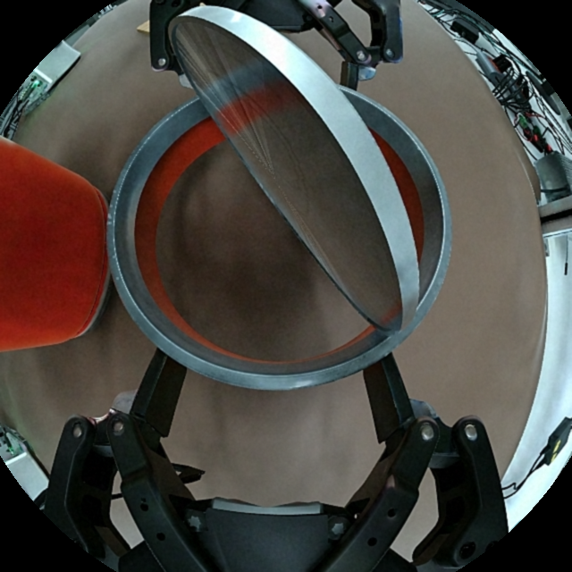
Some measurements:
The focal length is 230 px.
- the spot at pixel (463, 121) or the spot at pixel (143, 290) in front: spot at pixel (143, 290)
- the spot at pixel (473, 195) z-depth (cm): 18.2
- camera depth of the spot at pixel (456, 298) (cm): 18.1
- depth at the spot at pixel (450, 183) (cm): 18.3
